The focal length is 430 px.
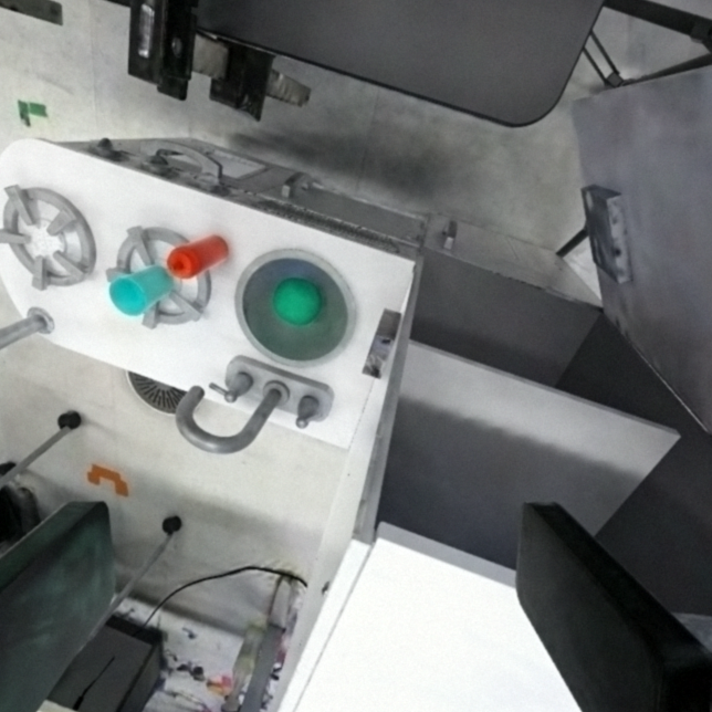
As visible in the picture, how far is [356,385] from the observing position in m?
0.59

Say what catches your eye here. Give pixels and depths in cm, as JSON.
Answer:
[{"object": "teal cup", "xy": [145, 284], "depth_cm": 49.9}, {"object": "green ball", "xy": [304, 303], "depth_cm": 56.0}, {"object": "faucet spout", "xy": [182, 419], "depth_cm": 47.8}]

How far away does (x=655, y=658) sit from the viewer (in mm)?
52

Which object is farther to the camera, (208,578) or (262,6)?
(208,578)

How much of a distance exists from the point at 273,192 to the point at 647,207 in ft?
1.51

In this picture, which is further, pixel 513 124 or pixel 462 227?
pixel 462 227

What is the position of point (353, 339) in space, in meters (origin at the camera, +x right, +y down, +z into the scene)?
(-0.005, -0.021, 0.564)

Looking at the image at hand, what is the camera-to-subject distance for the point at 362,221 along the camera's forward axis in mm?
614

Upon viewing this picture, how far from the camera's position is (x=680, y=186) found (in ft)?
0.94

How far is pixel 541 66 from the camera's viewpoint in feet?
0.65

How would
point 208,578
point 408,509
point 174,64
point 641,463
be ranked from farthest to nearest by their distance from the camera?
1. point 208,578
2. point 408,509
3. point 641,463
4. point 174,64

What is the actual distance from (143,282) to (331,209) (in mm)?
282

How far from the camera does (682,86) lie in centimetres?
25.2

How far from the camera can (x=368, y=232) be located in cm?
55.9

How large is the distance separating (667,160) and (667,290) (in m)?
0.10

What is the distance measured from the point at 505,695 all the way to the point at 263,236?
475 millimetres

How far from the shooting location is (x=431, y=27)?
197 millimetres

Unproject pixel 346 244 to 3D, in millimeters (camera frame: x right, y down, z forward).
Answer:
(-12, -132, 508)
